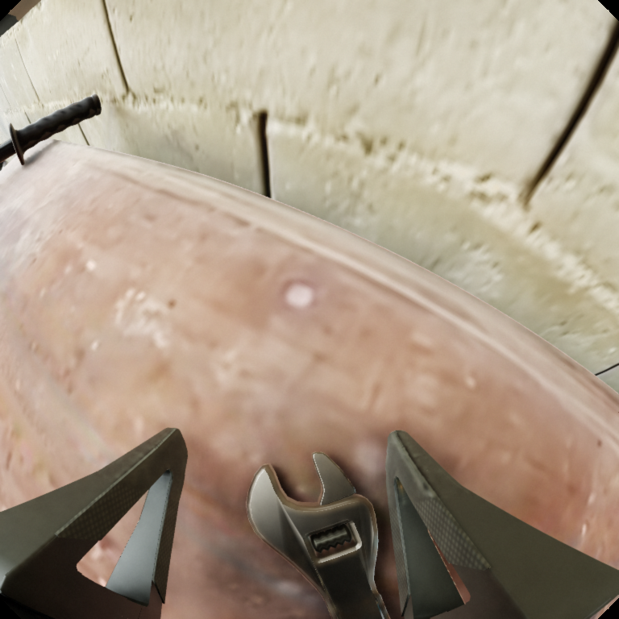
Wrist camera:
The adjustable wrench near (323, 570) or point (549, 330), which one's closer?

the adjustable wrench near (323, 570)

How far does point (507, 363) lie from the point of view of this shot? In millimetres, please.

approximately 120 millimetres

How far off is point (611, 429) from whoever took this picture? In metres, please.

approximately 0.10 metres

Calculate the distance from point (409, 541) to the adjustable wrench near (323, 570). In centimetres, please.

approximately 3 centimetres

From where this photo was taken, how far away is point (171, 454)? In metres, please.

approximately 0.08 metres

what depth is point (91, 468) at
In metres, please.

approximately 0.09 metres

